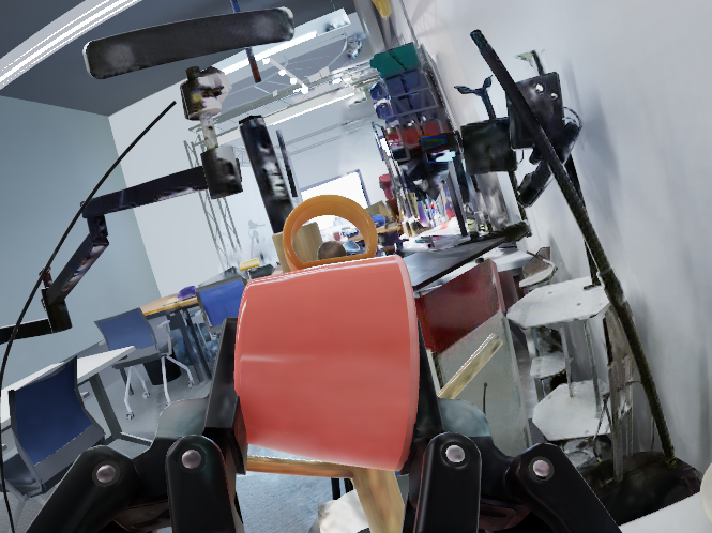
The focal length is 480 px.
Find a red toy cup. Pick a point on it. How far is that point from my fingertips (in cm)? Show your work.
Where the fingertips would meet: at (318, 338), depth: about 13.3 cm
Red toy cup: at (320, 336), depth: about 10.2 cm
Ahead = object depth - fingertip depth = 10.2 - 13.3 = -3.1 cm
Right of the fingertips: about 0.0 cm
Down from the fingertips: about -0.6 cm
Straight-line distance = sqrt(ahead^2 + right^2 + down^2) = sqrt((-3.1)^2 + 0.0^2 + (-0.6)^2) = 3.2 cm
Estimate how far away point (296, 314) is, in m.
0.107
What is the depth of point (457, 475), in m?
0.084
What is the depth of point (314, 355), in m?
0.101
